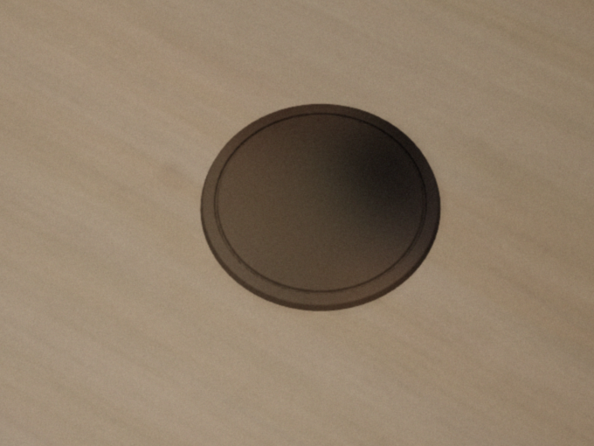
How far off is the cable grommet near (312,176) from whoever took this picture in cm? ~36.1 centimeters
What is the depth value of the spot at pixel (269,263) in cm? ~35.1 centimeters
the depth at the spot at pixel (109,59) in cm? ~38.0 centimeters
Estimate the true distance between the cable grommet near (312,176) and the spot at pixel (109,59). Measure in cm. ~5.4 centimeters
